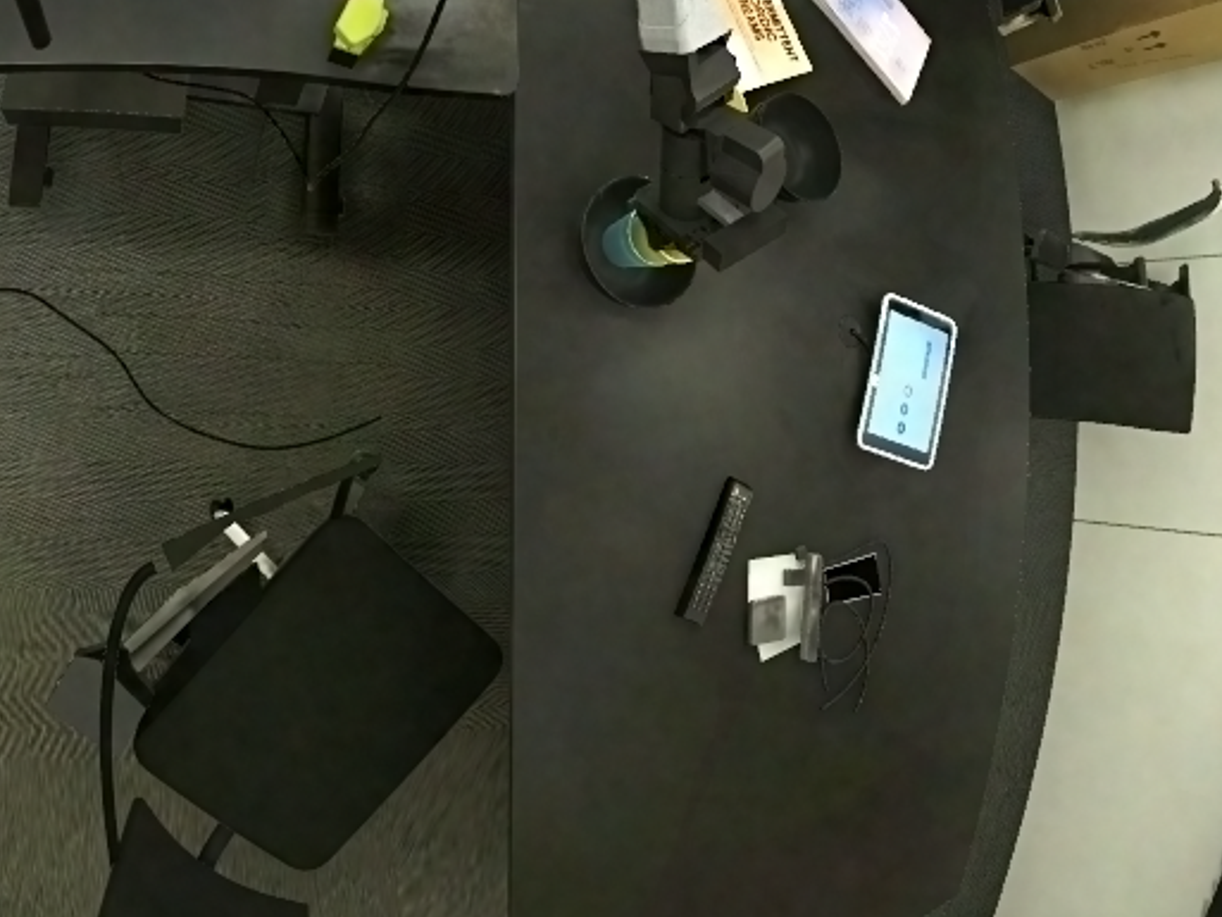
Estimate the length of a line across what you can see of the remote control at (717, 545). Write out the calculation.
Physical span ≈ 21.2 cm
Edges: (688, 621), (742, 481)
Span in the image = √((742 - 688)² + (621 - 481)²) = 150 px
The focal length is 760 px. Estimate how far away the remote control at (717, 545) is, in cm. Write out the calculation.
Distance from the camera = focal length · physical span / span in the image = 760 · 21.2 / 150 = 107.4 cm
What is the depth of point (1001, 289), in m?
1.351
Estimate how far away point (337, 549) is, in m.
1.119
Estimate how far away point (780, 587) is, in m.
1.100
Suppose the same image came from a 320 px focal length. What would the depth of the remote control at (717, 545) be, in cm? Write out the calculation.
Distance from the camera = focal length · physical span / span in the image = 320 · 21.2 / 150 = 45.2 cm
